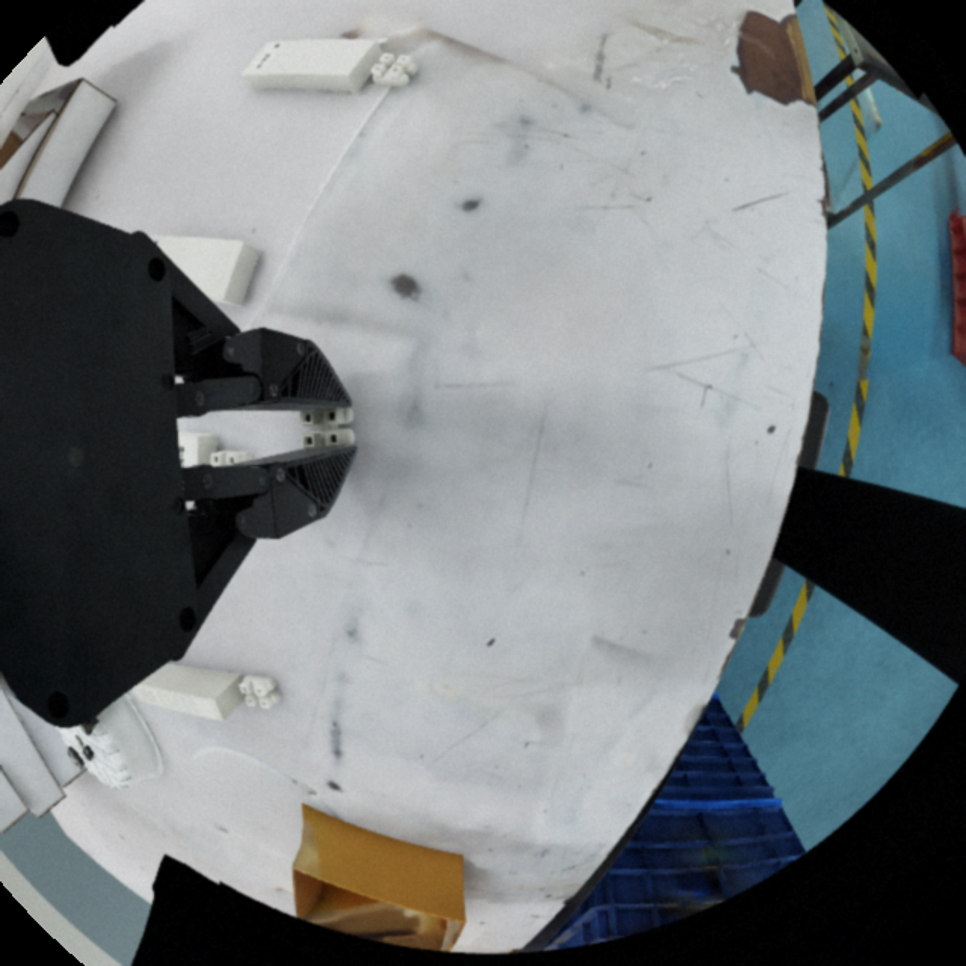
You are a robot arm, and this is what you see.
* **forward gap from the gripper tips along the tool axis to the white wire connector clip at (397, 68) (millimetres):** 6
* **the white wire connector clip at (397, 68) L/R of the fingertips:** right
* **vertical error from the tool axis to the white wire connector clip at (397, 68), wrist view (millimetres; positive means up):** 215
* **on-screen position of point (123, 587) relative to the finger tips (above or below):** below
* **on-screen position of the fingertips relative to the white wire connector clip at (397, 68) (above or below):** below
